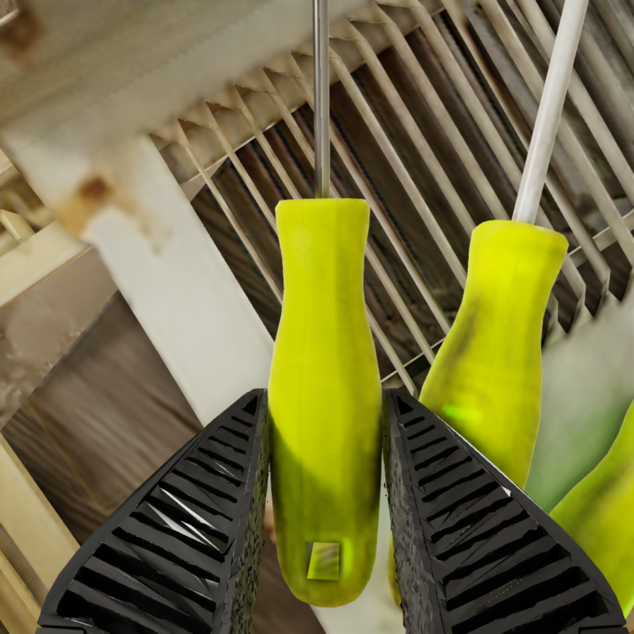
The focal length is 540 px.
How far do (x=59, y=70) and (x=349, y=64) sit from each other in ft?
0.25

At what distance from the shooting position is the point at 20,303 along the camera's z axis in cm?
93.1

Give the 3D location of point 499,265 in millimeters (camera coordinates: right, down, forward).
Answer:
(40, -11, 119)

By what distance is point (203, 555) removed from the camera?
0.266 ft

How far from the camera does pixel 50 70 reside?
13.7 cm

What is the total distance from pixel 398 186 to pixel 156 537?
4.97 inches

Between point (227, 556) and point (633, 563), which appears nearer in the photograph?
point (227, 556)

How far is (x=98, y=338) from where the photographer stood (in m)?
0.17

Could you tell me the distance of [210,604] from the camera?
0.08m

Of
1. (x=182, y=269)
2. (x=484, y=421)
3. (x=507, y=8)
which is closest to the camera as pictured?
(x=484, y=421)

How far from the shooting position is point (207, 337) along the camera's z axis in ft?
0.48

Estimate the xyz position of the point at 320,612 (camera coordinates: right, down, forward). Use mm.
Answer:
(1, 80, 146)

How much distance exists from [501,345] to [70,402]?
0.13 m

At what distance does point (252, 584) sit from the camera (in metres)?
0.09

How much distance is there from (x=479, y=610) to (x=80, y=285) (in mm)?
964

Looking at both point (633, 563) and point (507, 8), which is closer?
point (633, 563)

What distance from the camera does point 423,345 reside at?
14.4 centimetres
